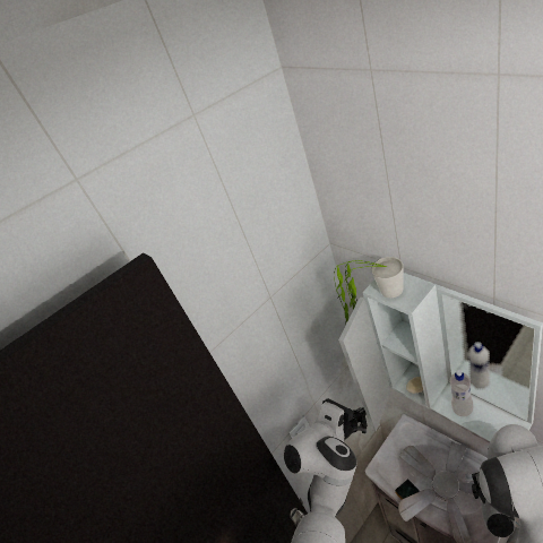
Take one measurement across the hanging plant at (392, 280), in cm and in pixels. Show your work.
Physical size ≈ 10.6 cm
Endpoints: (380, 259), (401, 294)
Size in the image = √((401 - 380)² + (294 - 259)²) = 41 px
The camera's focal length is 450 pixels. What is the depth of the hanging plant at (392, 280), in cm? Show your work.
Distance = focal length × physical size / size in the image = 450 × 10.6 / 41 = 116.3 cm
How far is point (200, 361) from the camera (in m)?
0.987
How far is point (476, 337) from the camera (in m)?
1.229
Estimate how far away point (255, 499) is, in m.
1.295
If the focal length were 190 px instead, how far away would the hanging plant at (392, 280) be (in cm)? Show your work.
Distance = focal length × physical size / size in the image = 190 × 10.6 / 41 = 49.1 cm
